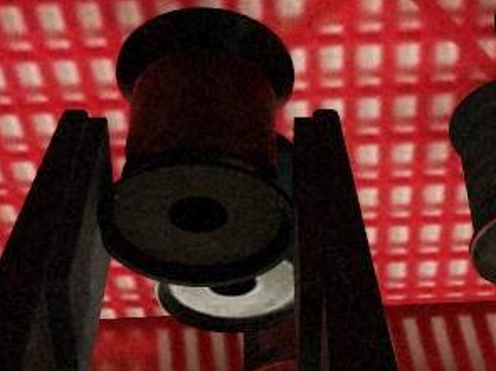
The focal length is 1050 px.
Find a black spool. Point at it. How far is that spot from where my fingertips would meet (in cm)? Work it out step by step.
Where the fingertips would meet: pixel (202, 171), depth ≈ 17.5 cm
Black spool: pixel (205, 128), depth ≈ 15.9 cm
Ahead = object depth - fingertip depth = 15.9 - 17.5 = -1.6 cm
Right of the fingertips ≈ 0.1 cm
Down from the fingertips ≈ -0.7 cm
Distance = √(ahead² + right² + down²) = √((-1.6)² + 0.1² + (-0.7)²) = 1.7 cm
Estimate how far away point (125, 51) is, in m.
0.178
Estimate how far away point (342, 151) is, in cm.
15.9
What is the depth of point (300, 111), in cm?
22.2
